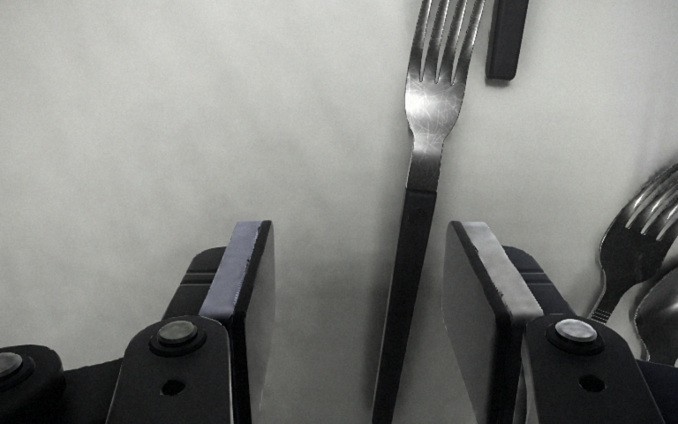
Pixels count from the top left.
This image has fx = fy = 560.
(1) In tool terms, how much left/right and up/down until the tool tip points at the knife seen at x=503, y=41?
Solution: Right by 4.9 cm and up by 3.7 cm.
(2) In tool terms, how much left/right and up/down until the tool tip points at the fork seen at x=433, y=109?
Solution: Right by 2.9 cm and up by 1.3 cm.
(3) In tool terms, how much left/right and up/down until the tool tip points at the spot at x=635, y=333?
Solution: Right by 11.9 cm and down by 8.0 cm.
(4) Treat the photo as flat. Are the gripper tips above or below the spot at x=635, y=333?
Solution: Above.
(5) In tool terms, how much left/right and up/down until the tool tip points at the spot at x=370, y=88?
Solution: Right by 0.7 cm and up by 2.0 cm.
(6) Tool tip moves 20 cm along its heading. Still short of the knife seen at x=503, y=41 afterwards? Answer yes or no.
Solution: No.
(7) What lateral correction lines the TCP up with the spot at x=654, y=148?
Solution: Right by 11.1 cm.
